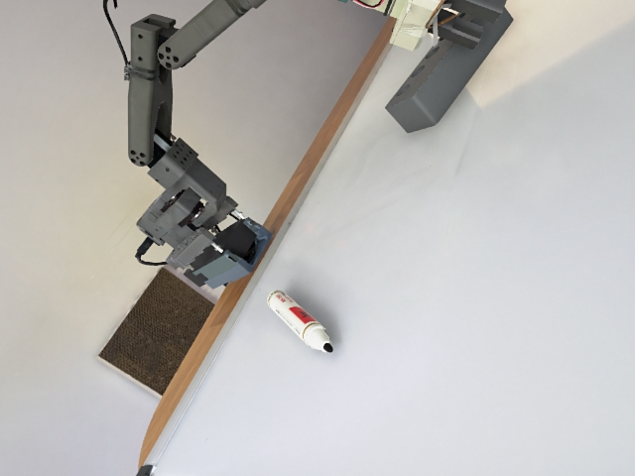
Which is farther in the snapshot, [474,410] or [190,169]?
[190,169]

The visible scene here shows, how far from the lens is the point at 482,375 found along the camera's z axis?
0.726 feet

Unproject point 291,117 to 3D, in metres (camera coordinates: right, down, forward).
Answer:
(-0.086, -0.393, 1.656)

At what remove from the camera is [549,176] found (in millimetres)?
283

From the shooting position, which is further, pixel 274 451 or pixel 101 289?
pixel 101 289

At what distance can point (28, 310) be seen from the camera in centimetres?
101.0

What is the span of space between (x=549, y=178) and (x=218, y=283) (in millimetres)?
440

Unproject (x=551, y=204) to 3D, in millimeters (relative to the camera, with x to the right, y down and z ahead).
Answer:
(122, -17, 265)

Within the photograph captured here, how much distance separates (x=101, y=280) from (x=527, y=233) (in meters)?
1.040

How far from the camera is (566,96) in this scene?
0.326 metres

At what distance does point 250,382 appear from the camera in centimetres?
38.3

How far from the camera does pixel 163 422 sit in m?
0.475

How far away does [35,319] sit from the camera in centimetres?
101.3

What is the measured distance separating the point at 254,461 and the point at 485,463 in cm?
16.2

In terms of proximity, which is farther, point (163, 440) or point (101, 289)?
point (101, 289)

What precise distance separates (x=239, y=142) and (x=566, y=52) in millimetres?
1200

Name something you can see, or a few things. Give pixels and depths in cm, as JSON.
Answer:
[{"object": "white whiteboard marker", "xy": [314, 338], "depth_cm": 32.7}]

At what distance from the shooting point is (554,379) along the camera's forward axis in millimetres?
194
